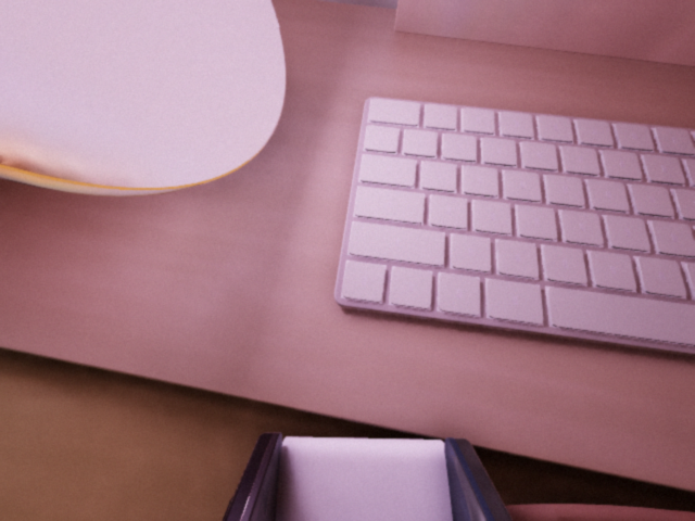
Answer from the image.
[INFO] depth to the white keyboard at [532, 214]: 12.4 cm
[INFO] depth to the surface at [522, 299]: 11.1 cm
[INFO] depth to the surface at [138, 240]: 12.7 cm
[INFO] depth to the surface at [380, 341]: 11.0 cm
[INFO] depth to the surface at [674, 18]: 16.1 cm
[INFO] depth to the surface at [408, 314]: 11.0 cm
